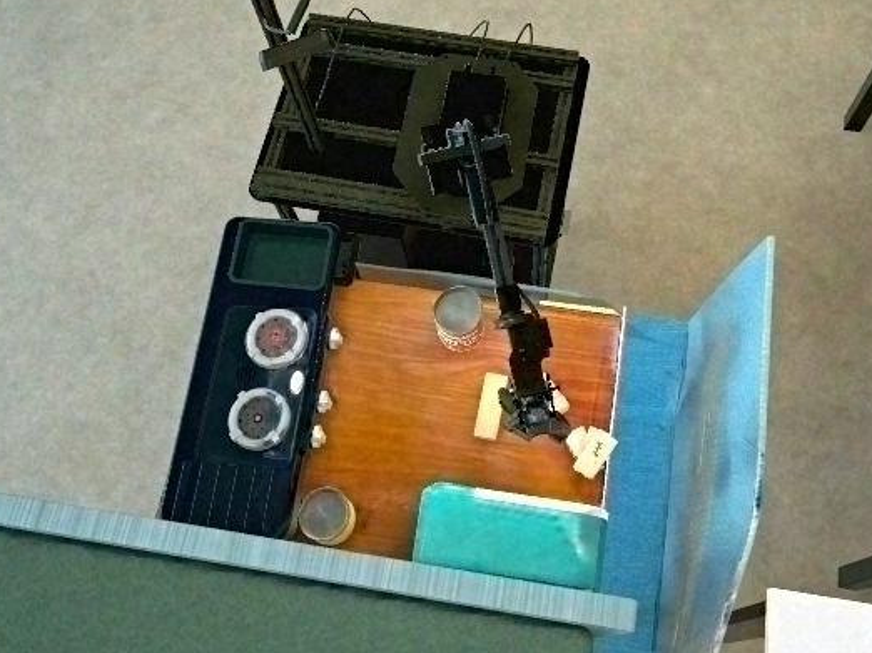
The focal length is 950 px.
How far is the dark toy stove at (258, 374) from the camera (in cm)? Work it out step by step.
Physical size ≈ 18.5 cm
Endpoints: (194, 359), (323, 389)
Apparent size = √((323 − 194)² + (389 − 359)²) = 132 px
Depth = focal length × physical size ÷ apparent size = 950 × 18.5 ÷ 132 = 133.1 cm
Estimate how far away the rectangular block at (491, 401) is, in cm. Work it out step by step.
Physical size ≈ 9.1 cm
Endpoints: (484, 438), (497, 374)
Apparent size = √((497 − 484)² + (438 − 374)²) = 65 px
Depth = focal length × physical size ÷ apparent size = 950 × 9.1 ÷ 65 = 133.0 cm
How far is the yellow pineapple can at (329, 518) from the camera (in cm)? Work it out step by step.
Physical size ≈ 8.0 cm
Endpoints: (306, 496), (348, 537)
Apparent size = √((348 − 306)² + (537 − 496)²) = 59 px
Depth = focal length × physical size ÷ apparent size = 950 × 8.0 ÷ 59 = 128.8 cm
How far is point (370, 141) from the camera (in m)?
1.51
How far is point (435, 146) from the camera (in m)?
1.33
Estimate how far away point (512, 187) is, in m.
1.44
